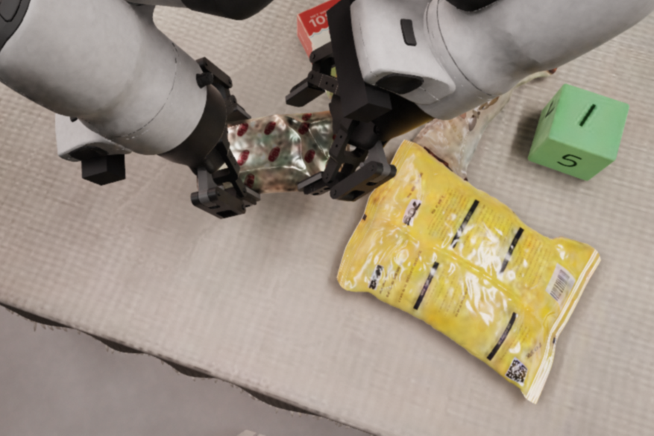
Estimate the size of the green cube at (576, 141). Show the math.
Actual size: about 9.4 cm
Edge pixels: (566, 173), (592, 92)
Size in the image = sqrt((592 - 566)^2 + (173 - 92)^2) = 85 px
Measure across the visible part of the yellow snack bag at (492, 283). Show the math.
Actual size: about 23.8 cm
Edge pixels: (365, 209), (565, 326)
Size in the image = sqrt((565 - 365)^2 + (326 - 209)^2) = 232 px
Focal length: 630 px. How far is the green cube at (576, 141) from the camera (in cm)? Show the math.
Depth = focal length * actual size / size in the image = 630 * 9.4 / 85 = 69.7 cm
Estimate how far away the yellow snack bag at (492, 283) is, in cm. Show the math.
Depth = focal length * actual size / size in the image = 630 * 23.8 / 232 = 64.6 cm
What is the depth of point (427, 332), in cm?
67.9
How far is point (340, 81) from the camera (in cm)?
46.5
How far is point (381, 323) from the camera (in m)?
0.69
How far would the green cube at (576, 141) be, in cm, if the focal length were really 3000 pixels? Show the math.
Depth = focal length * actual size / size in the image = 3000 * 9.4 / 85 = 331.8 cm
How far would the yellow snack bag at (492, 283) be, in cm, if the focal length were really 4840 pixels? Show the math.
Depth = focal length * actual size / size in the image = 4840 * 23.8 / 232 = 496.5 cm
